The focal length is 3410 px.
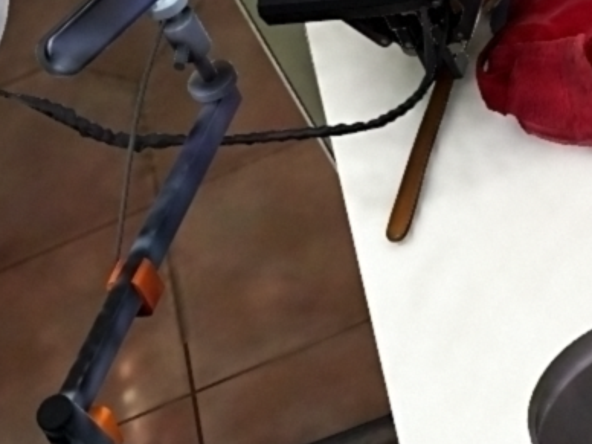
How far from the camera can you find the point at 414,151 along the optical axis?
8.388ft

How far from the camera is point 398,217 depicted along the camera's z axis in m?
2.514

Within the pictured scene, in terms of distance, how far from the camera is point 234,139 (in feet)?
8.169

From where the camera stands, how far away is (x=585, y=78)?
244.5cm

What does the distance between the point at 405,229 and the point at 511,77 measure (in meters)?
0.137

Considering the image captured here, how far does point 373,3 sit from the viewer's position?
242.3 cm

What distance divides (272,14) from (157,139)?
4.83 inches

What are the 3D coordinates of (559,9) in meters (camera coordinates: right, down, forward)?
(0.196, -0.158, 2.535)

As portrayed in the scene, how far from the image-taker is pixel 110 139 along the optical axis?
2442mm

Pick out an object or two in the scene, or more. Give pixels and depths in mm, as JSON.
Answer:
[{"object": "wooden utensil", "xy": [409, 185], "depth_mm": 2533}]

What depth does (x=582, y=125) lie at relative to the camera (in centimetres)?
246.0

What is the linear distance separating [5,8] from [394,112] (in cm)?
29.0

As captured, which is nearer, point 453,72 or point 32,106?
point 32,106

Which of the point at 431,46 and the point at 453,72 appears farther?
the point at 453,72

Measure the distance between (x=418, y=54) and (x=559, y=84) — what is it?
0.157m

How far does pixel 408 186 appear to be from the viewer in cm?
253.3

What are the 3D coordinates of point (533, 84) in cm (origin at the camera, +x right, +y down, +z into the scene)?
(17.3, -10.0, 248.3)
